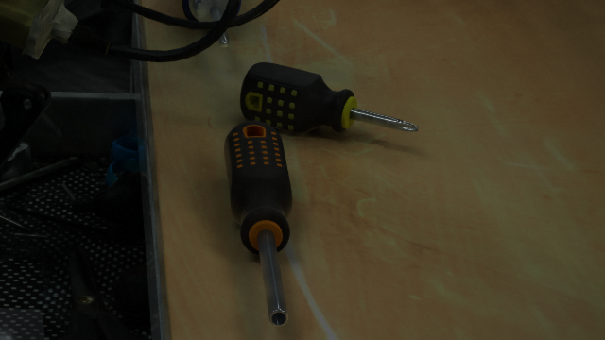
How far back from the lens is the orange black dotted screwdriver at x=269, y=202?
78.8 centimetres
Let me know the depth of the surface at x=450, y=174.
89.4 centimetres
How far does the camera sit from the surface at x=422, y=24?
110.5 centimetres
I need the depth offset of the surface at x=292, y=41 relative to the surface at x=175, y=242, please.
25.9 centimetres
distance camera the surface at x=98, y=247
105.8 centimetres
quick q: the surface at x=596, y=280 farther from cam than the surface at x=0, y=159?
nope
How far does the surface at x=422, y=24 sit from the orange black dotted screwdriver at x=269, y=202?
34.6 centimetres
